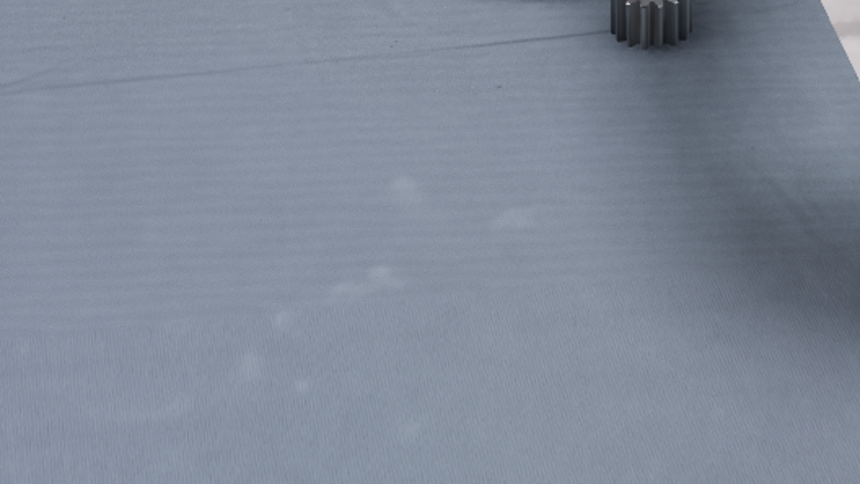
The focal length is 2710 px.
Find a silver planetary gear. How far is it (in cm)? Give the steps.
Position in the image: (653, 18)
Endpoints: (610, 8), (691, 8)
Size in the image = 691 - 610 = 81 px
Physical size ~ 4.2 cm
Distance = focal length * physical size / size in the image = 2710 * 4.2 / 81 = 140.5 cm
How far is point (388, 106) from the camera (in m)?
1.361
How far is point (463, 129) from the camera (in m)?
1.339
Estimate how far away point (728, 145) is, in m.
1.314
